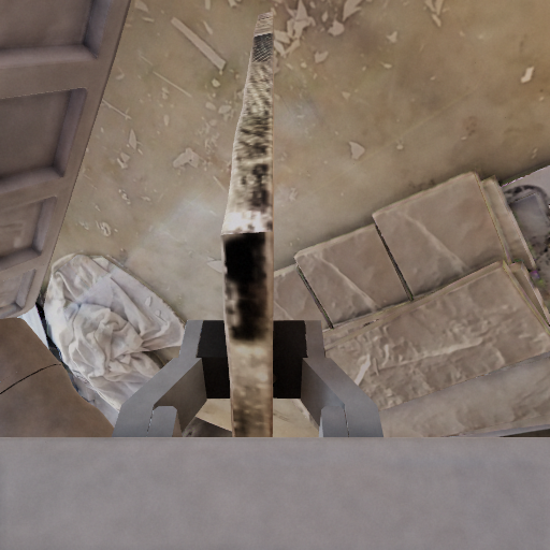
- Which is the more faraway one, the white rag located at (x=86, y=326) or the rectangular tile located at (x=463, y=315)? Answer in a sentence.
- The more distant is the white rag.
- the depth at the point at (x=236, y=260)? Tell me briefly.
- Approximately 102 mm.
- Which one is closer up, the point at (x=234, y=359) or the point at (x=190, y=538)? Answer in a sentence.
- The point at (x=190, y=538) is closer to the camera.
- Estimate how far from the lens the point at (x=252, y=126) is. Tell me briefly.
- Approximately 150 mm.
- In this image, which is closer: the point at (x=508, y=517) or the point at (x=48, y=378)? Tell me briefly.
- The point at (x=508, y=517), I think.
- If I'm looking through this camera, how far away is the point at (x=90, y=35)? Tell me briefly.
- 352 mm or so.
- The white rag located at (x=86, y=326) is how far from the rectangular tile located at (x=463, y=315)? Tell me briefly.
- Estimated: 517 mm.
